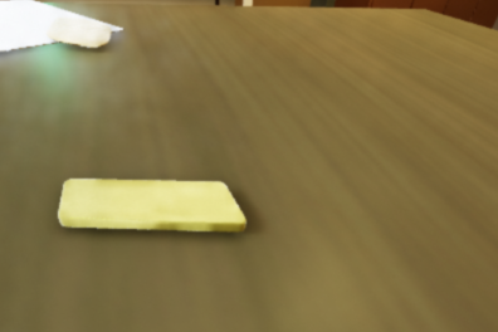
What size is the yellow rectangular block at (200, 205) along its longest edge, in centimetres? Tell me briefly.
Approximately 8.7 cm.
